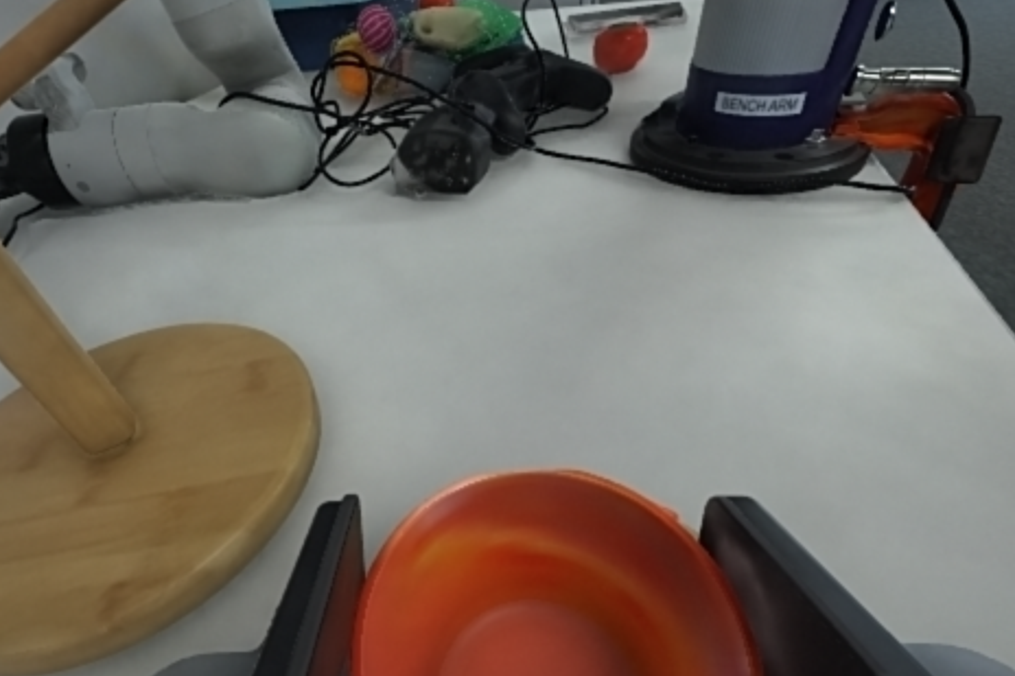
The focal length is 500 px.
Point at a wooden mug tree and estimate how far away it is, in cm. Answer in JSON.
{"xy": [171, 427], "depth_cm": 20.6}
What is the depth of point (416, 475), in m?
0.20
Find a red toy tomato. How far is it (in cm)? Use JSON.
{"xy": [609, 53], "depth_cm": 55.9}
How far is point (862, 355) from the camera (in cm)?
21.7
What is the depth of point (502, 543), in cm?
10.7
